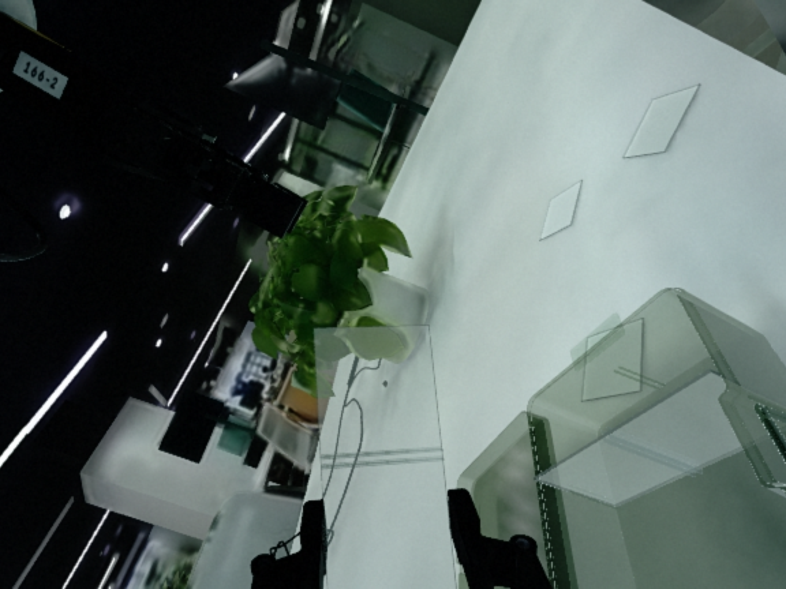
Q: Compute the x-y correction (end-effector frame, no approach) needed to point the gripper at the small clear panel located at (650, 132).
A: right: 21.6 centimetres / up: 16.7 centimetres
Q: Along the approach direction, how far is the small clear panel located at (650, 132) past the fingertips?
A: 20.8 centimetres
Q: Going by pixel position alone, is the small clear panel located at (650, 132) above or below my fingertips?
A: above
